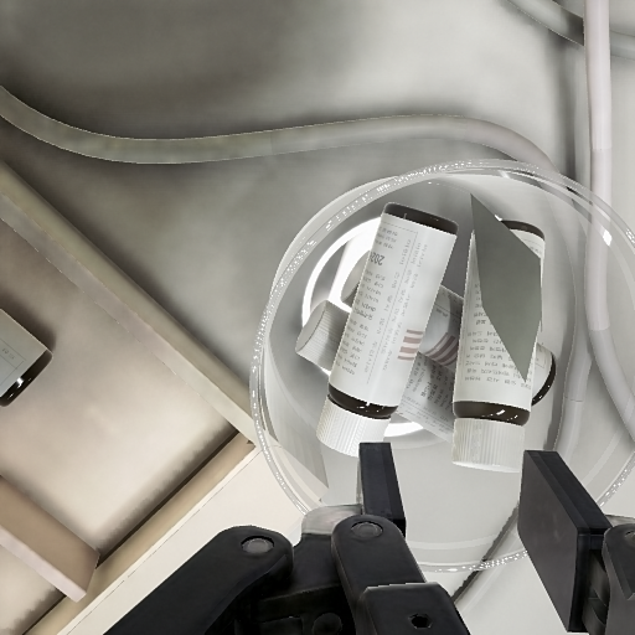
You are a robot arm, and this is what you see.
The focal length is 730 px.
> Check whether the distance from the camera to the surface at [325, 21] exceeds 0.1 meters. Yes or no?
yes
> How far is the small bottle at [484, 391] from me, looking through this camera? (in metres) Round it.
about 0.22 meters
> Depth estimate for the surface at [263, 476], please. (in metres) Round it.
about 0.25 meters
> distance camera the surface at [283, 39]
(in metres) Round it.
about 0.24 meters
